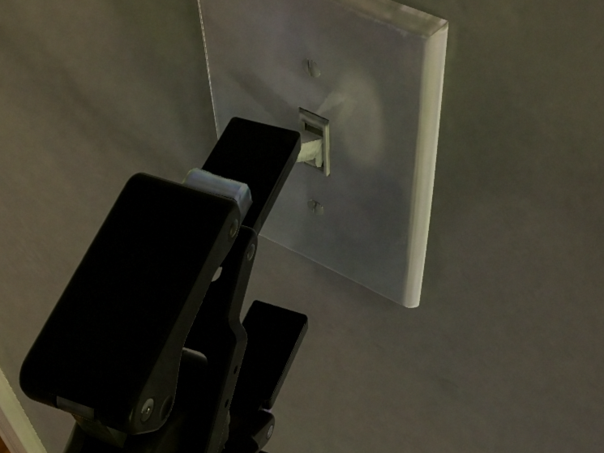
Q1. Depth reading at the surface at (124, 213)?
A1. around 21.7 centimetres

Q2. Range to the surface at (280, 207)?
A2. around 32.7 centimetres

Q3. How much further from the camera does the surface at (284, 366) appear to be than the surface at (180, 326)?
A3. around 11.9 centimetres

